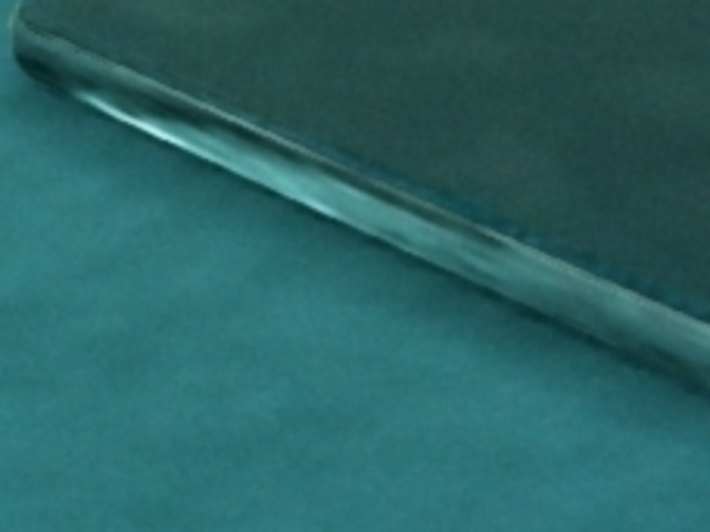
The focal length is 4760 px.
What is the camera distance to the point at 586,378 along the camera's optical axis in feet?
1.682

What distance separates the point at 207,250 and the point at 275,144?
16mm

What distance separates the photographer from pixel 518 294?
0.527 meters

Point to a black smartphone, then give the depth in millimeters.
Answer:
[490,88], 565 millimeters

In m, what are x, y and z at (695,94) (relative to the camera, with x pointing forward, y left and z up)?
(0.555, -0.040, 0.020)

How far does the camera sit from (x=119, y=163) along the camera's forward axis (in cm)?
58.2

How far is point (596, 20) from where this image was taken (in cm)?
58.0

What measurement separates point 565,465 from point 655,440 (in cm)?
1.0

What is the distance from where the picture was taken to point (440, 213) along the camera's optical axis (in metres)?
0.536

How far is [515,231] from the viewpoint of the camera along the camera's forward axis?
20.76 inches

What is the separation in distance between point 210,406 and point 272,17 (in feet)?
0.296

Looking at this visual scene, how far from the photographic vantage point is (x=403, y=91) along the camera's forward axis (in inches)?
22.35

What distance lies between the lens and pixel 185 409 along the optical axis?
51.8cm

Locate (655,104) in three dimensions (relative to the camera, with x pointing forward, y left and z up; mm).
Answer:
(554, -35, 19)
